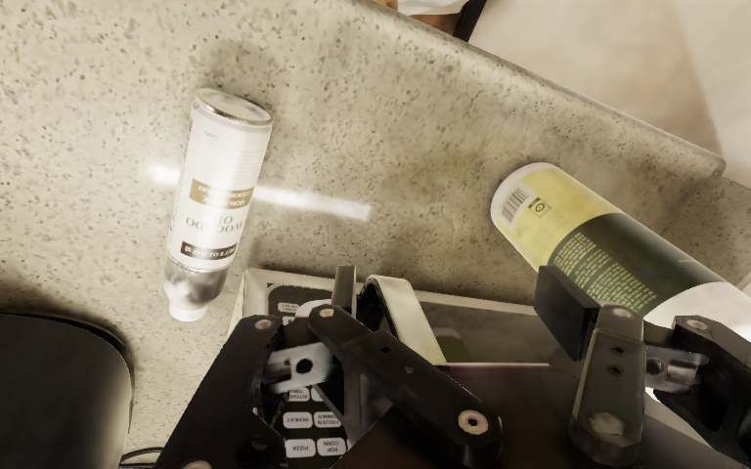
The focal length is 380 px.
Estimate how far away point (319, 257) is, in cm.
38.0
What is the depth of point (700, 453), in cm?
7.4
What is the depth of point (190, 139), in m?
0.249
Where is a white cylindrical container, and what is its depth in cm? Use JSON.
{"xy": [219, 177], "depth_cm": 25.5}
